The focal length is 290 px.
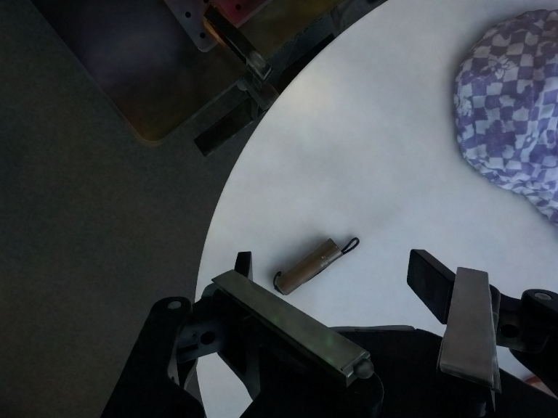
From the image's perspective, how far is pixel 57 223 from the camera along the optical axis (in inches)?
42.02

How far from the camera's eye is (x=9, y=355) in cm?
112.5

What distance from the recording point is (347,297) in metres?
0.397

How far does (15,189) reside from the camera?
104.0cm

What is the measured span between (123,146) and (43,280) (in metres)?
0.600

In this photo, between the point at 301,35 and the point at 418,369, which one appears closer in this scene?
the point at 418,369

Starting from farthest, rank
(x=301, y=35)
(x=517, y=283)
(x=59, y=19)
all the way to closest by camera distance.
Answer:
(x=301, y=35) > (x=517, y=283) > (x=59, y=19)

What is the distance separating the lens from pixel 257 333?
8.7 cm

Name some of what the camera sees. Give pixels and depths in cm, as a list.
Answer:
- flashlight (298,272): 36.3 cm

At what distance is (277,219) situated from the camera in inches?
14.78

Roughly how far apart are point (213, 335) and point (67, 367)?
1.444m

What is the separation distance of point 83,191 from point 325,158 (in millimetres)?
1037

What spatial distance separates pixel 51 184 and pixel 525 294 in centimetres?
131.8

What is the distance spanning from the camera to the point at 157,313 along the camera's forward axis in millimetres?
100

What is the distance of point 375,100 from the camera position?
1.186 ft

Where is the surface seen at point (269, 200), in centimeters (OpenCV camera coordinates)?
(-1.3, -1.1, 37.1)

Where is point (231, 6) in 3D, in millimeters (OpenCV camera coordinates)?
(-52, -223, 317)

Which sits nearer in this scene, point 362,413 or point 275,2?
point 362,413
